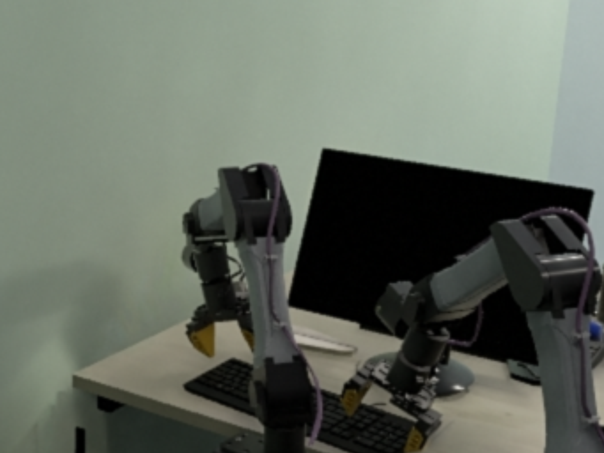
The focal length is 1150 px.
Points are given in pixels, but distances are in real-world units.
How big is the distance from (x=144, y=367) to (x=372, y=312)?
1.405ft

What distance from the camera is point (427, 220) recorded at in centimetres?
208.7

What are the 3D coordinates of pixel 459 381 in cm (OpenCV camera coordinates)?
(27.5, 27.4, 206.0)

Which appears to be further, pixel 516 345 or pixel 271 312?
pixel 516 345

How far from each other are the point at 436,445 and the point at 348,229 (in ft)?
1.541

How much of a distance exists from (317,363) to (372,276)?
0.644 ft

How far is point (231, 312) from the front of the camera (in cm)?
198.5

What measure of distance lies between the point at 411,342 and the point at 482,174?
0.463 meters

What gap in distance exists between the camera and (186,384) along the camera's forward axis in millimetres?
1988

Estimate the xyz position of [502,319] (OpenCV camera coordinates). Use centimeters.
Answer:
(33.8, 16.0, 200.8)

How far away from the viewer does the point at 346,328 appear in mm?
2349

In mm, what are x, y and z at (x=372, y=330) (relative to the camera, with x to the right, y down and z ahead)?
(141, 209, 2334)

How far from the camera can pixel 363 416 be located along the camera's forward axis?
74.53 inches

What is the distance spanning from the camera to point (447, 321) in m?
1.710

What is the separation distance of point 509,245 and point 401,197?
649 millimetres

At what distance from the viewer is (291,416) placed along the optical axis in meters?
1.693

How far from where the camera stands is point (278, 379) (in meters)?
1.682

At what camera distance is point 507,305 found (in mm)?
2008

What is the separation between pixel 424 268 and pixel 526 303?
626 millimetres
